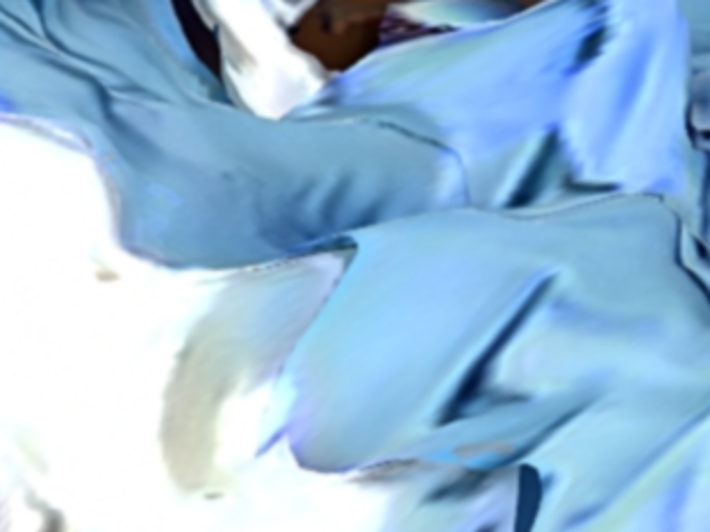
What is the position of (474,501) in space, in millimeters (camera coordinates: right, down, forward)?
(49, 97, 2057)

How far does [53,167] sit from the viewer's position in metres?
2.13

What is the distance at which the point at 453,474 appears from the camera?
206.4 centimetres

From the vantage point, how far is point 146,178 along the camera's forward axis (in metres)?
2.17

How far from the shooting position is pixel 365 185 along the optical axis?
222.5 centimetres

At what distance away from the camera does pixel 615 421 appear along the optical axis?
206.8 cm

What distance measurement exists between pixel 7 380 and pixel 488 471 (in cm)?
20.2

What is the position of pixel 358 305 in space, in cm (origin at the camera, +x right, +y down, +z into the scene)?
(0.1, 1.7, 212.2)

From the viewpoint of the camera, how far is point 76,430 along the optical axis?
6.753 ft

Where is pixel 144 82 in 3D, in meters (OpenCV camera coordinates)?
(-0.095, -0.082, 2.255)

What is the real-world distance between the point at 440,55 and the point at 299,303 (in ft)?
0.70

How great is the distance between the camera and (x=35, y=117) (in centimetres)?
215.1

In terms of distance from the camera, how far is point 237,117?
7.364 ft

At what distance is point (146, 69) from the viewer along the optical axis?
7.434 feet
